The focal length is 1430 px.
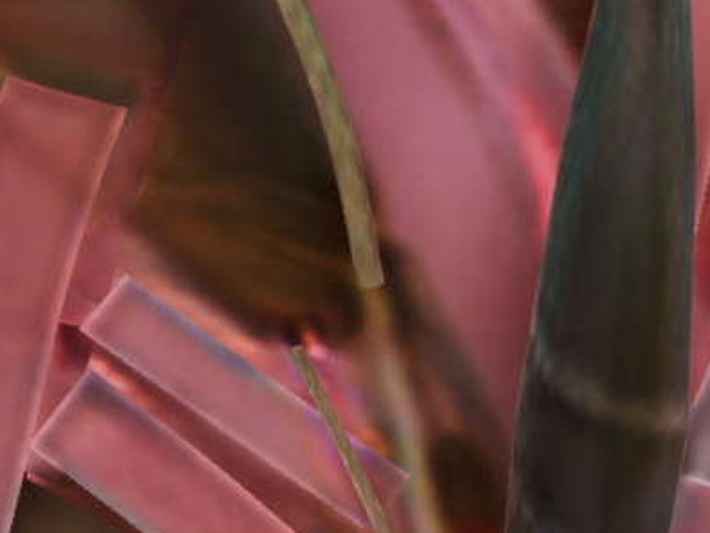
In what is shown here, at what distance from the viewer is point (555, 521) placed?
0.159 metres

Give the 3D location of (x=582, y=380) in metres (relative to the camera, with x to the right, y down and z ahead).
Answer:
(0.024, 0.012, 0.154)

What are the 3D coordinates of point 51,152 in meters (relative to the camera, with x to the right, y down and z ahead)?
(-0.034, -0.013, 0.157)

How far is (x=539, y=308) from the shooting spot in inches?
6.22

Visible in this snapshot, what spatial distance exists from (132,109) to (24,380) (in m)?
0.035

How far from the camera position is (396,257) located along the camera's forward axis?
0.172 m

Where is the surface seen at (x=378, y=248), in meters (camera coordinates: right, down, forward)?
(0.003, -0.002, 0.172)

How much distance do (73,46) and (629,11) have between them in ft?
0.202

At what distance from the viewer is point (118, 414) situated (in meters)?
0.170

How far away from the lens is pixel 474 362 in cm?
17.7

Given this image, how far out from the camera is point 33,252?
0.528 ft

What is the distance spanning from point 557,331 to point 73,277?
5.7 cm

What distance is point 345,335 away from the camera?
17.5cm

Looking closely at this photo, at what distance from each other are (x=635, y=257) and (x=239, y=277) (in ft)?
0.157

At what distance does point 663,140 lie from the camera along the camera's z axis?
14.8cm

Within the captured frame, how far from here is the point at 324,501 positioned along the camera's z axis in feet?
0.577
